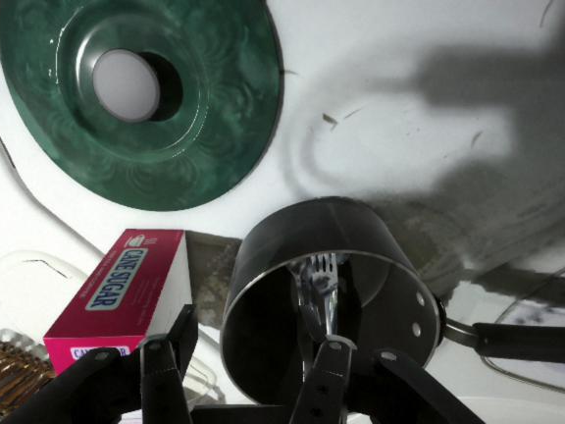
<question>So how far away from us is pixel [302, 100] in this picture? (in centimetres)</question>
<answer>Roughly 26 cm.</answer>
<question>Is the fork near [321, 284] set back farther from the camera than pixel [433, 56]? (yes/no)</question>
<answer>yes</answer>
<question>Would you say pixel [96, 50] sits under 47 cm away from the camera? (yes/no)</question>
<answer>yes</answer>
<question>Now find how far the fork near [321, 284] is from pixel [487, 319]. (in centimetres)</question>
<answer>roughly 20 cm</answer>
